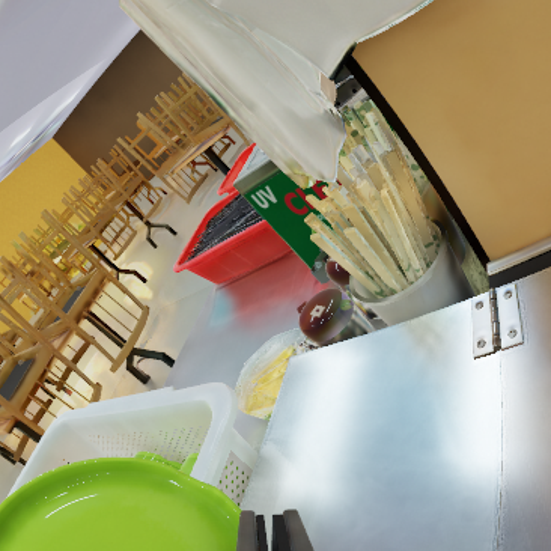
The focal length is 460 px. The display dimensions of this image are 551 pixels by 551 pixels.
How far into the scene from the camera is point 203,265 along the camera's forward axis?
0.973 meters

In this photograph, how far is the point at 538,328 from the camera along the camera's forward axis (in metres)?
0.286

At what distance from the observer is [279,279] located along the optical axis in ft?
2.810

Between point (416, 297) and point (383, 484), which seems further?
point (416, 297)

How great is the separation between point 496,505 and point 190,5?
357 millimetres

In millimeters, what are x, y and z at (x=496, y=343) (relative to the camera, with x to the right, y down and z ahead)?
(156, 51, 298)

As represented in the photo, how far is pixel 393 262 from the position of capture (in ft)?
1.236

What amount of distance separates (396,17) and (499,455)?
0.274 meters

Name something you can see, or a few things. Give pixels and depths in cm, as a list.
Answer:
- wrapped wooden chopsticks (380, 246): 35.7 cm

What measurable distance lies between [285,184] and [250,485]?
41.9cm

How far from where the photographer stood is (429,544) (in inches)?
9.23

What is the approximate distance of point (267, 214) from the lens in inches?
27.37

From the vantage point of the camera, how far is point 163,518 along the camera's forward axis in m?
0.131

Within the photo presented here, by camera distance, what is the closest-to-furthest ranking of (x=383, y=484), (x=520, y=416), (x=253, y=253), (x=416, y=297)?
(x=520, y=416), (x=383, y=484), (x=416, y=297), (x=253, y=253)

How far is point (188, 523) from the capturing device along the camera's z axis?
132mm

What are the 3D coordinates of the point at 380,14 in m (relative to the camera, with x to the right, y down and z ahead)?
(0.067, -0.157, 0.243)

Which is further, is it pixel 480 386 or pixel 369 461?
pixel 369 461

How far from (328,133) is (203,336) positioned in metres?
0.655
